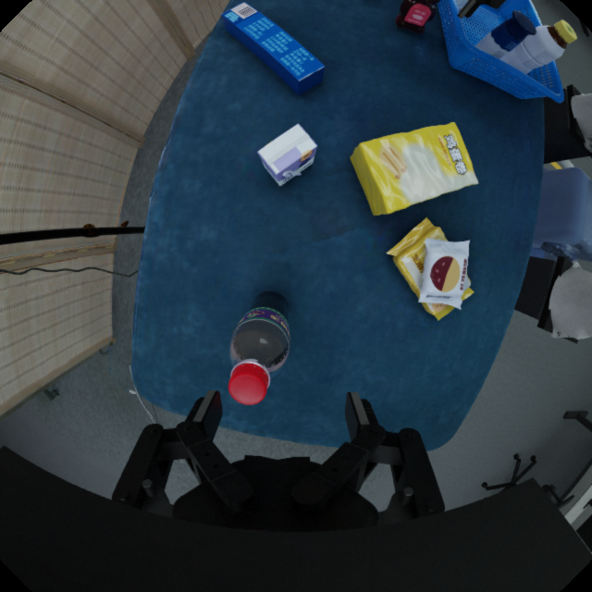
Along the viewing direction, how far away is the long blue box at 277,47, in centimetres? Approx. 29 cm
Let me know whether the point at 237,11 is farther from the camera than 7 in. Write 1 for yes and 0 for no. 1
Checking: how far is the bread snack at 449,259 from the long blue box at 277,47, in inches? Approx. 16 in
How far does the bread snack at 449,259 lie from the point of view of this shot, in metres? Approx. 0.35 m
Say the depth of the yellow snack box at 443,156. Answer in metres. Approx. 0.31 m
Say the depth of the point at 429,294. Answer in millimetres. Approx. 371 mm
